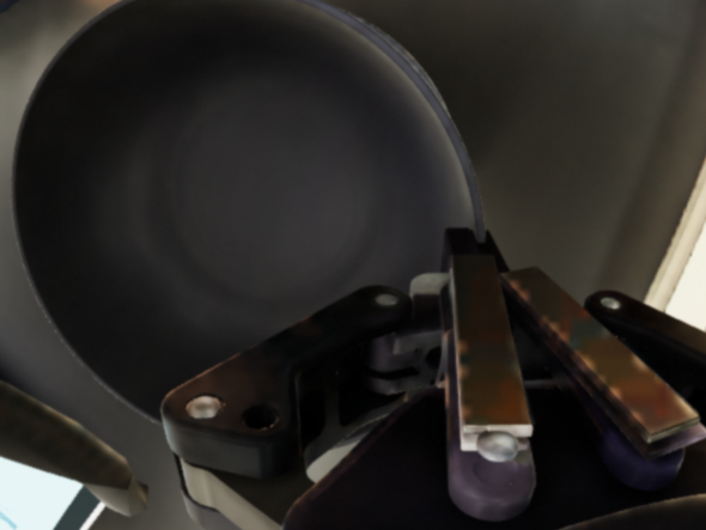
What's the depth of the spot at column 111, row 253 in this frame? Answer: Around 237 mm
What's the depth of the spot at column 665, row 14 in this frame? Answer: Around 244 mm
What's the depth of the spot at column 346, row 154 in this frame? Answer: Around 217 mm
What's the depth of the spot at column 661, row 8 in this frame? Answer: Around 244 mm
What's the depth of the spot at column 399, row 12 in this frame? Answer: Around 277 mm
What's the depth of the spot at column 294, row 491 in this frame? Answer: Around 83 mm
